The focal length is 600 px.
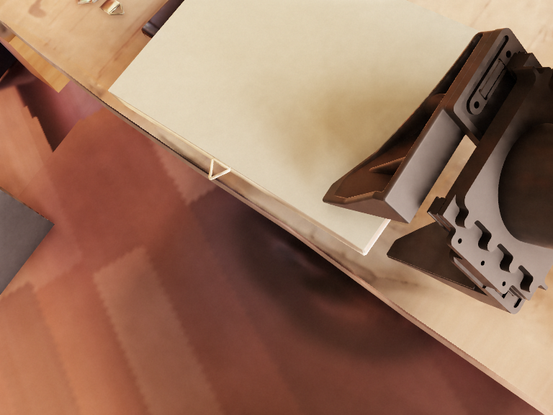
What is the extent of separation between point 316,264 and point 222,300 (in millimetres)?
89

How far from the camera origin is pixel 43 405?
53.0 cm

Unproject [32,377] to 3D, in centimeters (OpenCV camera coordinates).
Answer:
(-22.0, 15.3, 54.2)

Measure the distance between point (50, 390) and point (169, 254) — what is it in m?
0.16

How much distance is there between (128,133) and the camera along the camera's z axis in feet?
2.04

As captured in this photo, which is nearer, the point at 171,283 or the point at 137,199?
the point at 171,283

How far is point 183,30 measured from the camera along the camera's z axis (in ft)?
1.43

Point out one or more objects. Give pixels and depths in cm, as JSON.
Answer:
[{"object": "small metallic trinket", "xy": [114, 3], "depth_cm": 54.3}]

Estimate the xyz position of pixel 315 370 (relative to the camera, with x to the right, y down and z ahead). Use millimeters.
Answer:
(32, 134, 491)

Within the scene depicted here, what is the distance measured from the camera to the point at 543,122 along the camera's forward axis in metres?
0.28

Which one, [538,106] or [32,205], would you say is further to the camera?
[32,205]

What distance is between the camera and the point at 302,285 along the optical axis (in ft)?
1.71

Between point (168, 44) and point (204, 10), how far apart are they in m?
0.04

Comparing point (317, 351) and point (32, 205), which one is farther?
point (32, 205)

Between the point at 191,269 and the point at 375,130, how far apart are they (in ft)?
0.81

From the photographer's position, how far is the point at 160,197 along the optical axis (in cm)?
58.4

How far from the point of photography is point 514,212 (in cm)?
26.5

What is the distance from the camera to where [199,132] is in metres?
0.40
